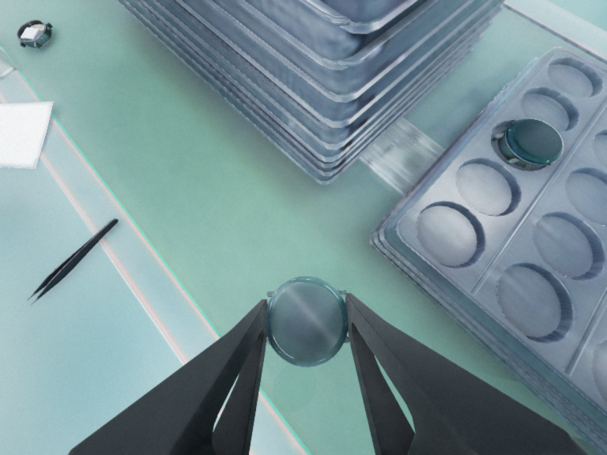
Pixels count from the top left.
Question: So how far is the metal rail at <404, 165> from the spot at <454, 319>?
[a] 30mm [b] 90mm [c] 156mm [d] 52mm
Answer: [c] 156mm

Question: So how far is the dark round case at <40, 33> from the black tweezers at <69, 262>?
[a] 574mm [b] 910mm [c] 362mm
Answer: [c] 362mm

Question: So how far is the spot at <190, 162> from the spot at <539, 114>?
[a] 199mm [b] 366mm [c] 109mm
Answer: [b] 366mm

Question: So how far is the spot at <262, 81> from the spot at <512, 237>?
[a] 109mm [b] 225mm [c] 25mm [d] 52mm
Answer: [b] 225mm

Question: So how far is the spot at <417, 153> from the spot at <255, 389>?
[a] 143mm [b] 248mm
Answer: [b] 248mm

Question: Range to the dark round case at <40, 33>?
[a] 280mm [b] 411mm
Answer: [a] 280mm

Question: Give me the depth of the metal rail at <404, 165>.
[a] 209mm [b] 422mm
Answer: [a] 209mm

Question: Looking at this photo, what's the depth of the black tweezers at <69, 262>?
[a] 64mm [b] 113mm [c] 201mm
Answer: [c] 201mm

